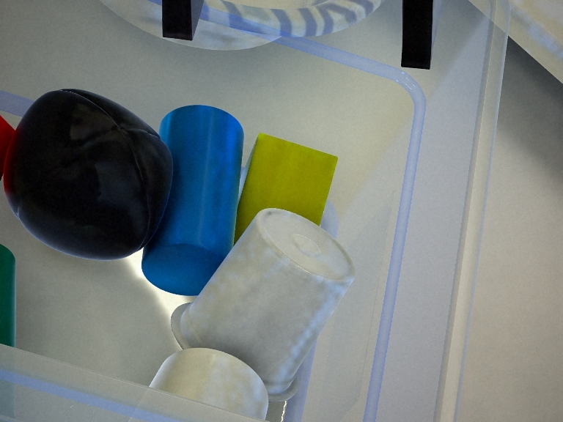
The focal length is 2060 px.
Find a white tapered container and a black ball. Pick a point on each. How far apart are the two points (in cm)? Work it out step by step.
White tapered container: pixel (271, 298), depth ~ 64.9 cm
Black ball: pixel (70, 145), depth ~ 65.9 cm
Gap across the image ~ 8.1 cm
Depth gap = 65.9 - 64.9 = 1.0 cm
Straight-line distance = sqrt(gap across the image**2 + depth gap**2) = sqrt(8.1**2 + 1.0**2) = 8.2 cm
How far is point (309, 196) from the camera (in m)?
0.713
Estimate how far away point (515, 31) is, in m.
0.778
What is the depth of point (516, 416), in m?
0.714
